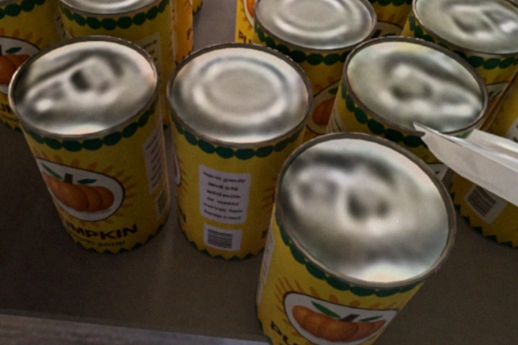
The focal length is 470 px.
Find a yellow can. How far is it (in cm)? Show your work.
Pixel: (346, 250)
Edge pixels: (275, 192), (405, 304)
Size in the image = sqrt((405 - 275)**2 + (304 - 192)**2) = 172 px
Physical size ~ 5.1 cm
Depth = focal length * physical size / size in the image = 470 * 5.1 / 172 = 13.9 cm
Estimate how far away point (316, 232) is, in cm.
14.0
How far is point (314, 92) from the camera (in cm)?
21.2
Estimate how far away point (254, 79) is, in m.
0.183
